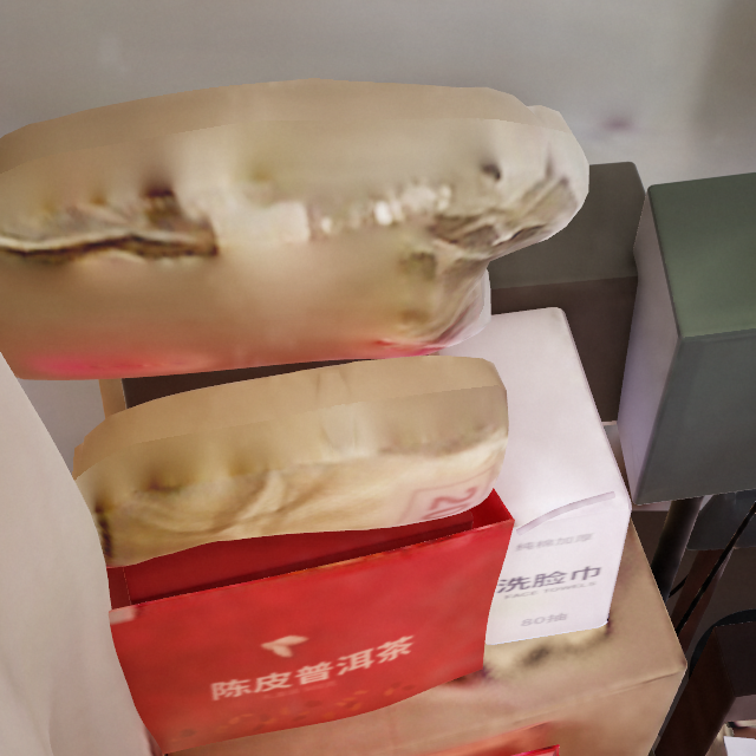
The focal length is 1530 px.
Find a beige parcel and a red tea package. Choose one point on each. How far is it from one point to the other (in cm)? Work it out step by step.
Beige parcel: pixel (168, 460), depth: about 80.5 cm
Red tea package: pixel (201, 639), depth: about 89.6 cm
Difference in the image plane: about 11.0 cm
Depth difference = 89.6 - 80.5 = 9.1 cm
Distance = sqrt(difference in the image plane^2 + depth difference^2) = sqrt(11.0^2 + 9.1^2) = 14.3 cm
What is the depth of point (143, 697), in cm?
93.5
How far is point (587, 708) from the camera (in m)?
1.062
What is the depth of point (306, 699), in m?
0.988
